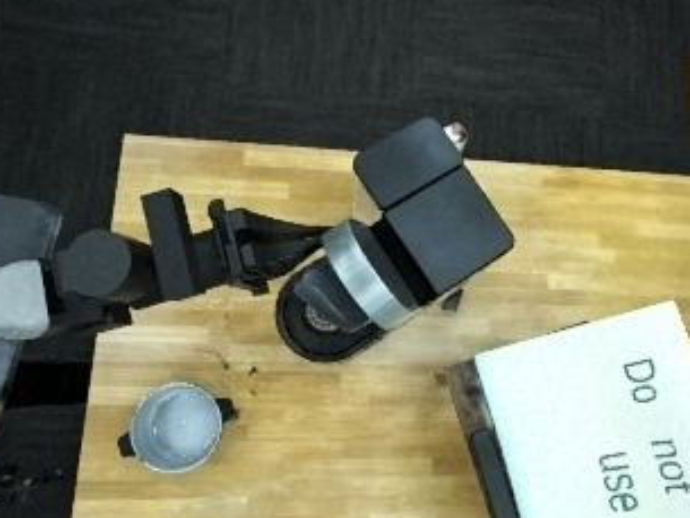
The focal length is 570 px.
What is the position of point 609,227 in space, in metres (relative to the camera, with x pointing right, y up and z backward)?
(0.484, 0.058, -0.987)

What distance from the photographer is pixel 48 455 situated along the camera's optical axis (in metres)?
1.616

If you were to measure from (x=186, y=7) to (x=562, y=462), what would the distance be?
1.737 meters

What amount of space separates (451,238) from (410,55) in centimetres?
132.6

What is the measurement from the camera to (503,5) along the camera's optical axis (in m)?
1.864

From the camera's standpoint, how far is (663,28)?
6.066 feet

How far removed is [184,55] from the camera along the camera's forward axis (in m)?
1.830

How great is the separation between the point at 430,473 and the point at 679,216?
65.0cm

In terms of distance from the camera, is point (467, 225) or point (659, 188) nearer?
point (467, 225)

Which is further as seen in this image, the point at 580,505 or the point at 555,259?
the point at 555,259

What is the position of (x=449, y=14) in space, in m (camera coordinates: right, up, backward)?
(0.348, 0.805, -1.857)

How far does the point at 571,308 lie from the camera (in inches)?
37.78

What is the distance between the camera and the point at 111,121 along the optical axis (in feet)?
5.873

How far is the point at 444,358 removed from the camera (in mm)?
947

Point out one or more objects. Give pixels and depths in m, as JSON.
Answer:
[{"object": "water tank lid", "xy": [403, 166], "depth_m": 0.687}, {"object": "black coffeemaker", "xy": [406, 238], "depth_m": 0.667}]

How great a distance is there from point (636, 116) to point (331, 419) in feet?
4.920

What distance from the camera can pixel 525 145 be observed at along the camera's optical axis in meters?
1.768

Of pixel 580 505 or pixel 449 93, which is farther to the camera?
pixel 449 93
